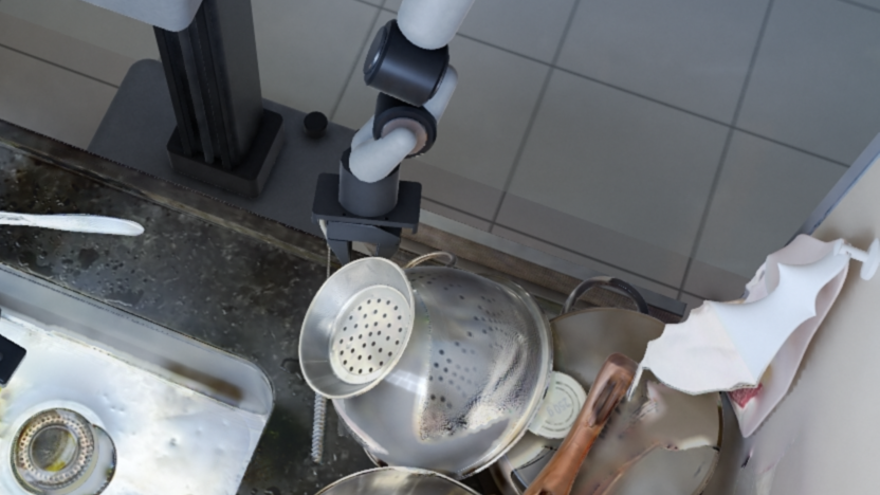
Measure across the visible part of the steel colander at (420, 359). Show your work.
Physical size ≈ 23.1 cm
Edges: (299, 340), (549, 381)
Size in the image = sqrt((549 - 299)^2 + (381 - 340)^2) = 253 px
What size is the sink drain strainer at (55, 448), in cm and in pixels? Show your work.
Physical size ≈ 8.9 cm
Edges: (24, 480), (84, 420)
Size in the image = sqrt((84 - 24)^2 + (480 - 420)^2) = 85 px
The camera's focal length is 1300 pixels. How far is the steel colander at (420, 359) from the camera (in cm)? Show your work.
Distance from the camera = focal length * physical size / size in the image = 1300 * 23.1 / 253 = 118.7 cm
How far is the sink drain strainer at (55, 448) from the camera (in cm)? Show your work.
Distance from the camera = focal length * physical size / size in the image = 1300 * 8.9 / 85 = 136.1 cm
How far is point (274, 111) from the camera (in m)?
2.127
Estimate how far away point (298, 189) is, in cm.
215.8
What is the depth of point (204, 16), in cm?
165.2
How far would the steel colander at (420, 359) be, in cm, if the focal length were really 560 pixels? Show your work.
Distance from the camera = focal length * physical size / size in the image = 560 * 23.1 / 253 = 51.1 cm
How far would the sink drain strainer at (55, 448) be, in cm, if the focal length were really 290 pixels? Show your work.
Distance from the camera = focal length * physical size / size in the image = 290 * 8.9 / 85 = 30.4 cm
